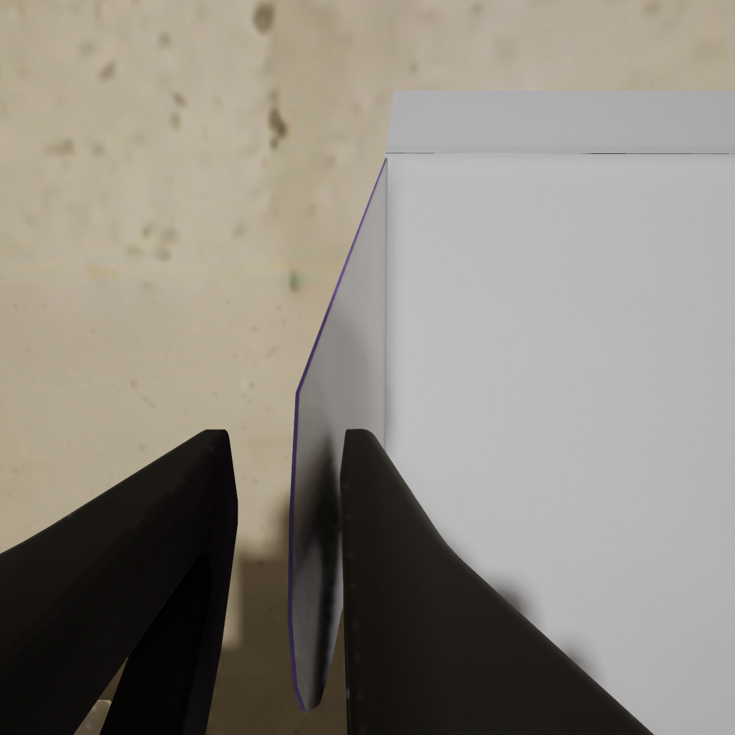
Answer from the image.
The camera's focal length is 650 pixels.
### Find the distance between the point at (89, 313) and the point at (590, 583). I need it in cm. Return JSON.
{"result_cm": 28.8}

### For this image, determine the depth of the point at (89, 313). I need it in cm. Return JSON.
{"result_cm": 33.5}

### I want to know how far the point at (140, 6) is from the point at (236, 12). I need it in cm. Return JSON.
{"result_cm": 4.9}

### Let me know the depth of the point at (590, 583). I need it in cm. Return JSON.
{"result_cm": 12.8}

